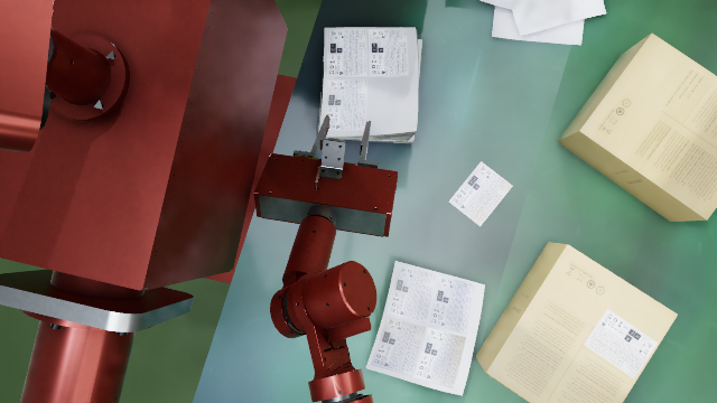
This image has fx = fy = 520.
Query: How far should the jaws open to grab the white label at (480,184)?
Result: 0.081 metres.
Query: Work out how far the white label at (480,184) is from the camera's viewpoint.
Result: 0.817 metres.
